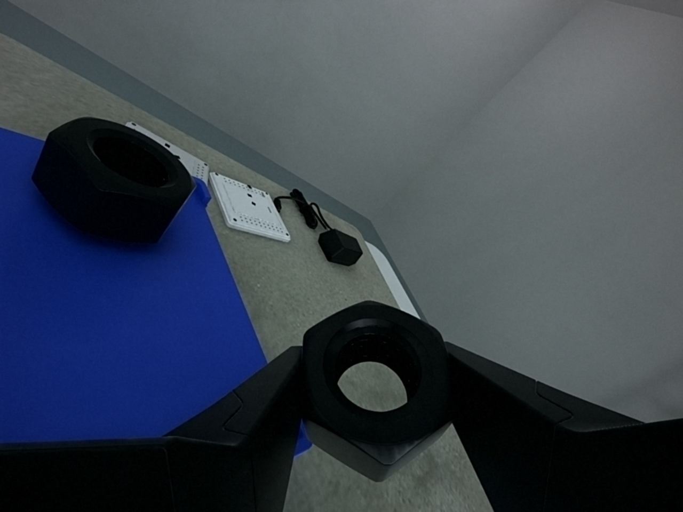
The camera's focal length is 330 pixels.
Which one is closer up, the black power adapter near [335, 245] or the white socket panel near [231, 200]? The white socket panel is the nearer one.
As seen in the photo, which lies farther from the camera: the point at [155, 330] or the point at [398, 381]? The point at [398, 381], it's more distant.
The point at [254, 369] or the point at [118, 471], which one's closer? That's the point at [118, 471].
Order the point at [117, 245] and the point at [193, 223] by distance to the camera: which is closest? The point at [117, 245], I think.
